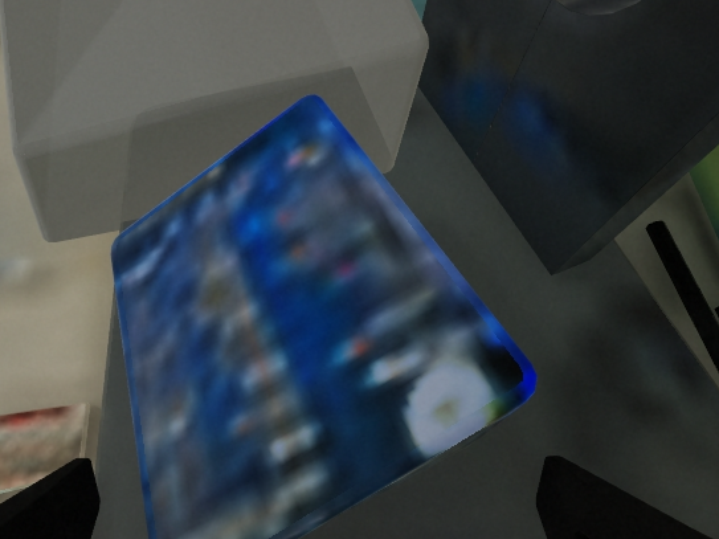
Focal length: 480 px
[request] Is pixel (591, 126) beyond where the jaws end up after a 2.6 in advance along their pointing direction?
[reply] no
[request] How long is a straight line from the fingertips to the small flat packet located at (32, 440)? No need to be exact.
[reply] 9 cm
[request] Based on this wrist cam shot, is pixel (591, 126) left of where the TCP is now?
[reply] no
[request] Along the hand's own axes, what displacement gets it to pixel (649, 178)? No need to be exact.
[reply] right 8 cm; up 6 cm; forward 3 cm
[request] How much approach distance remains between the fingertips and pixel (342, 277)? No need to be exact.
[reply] 2 cm
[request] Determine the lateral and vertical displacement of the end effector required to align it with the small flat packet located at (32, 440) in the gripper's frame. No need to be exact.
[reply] left 8 cm; down 2 cm
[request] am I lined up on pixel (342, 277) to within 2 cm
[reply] no
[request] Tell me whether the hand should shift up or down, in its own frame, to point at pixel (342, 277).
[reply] up
